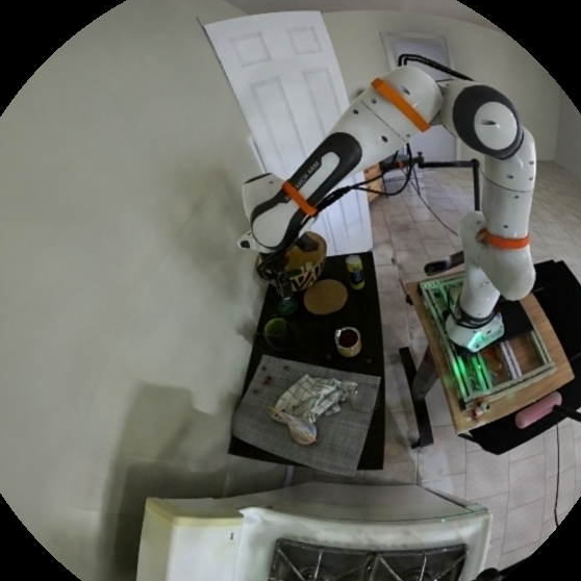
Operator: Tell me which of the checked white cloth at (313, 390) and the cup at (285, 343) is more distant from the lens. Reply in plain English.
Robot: It would be the cup.
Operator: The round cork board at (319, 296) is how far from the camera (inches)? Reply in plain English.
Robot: Roughly 38.7 inches from the viewpoint.
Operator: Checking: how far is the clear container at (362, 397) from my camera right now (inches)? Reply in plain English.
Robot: 26.1 inches.
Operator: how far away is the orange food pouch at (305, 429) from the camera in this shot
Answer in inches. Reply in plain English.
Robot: 21.4 inches from the camera.
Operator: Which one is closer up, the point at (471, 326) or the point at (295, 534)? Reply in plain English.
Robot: The point at (295, 534) sits closer.
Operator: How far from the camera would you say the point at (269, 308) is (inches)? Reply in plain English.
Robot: It's 40.9 inches away.
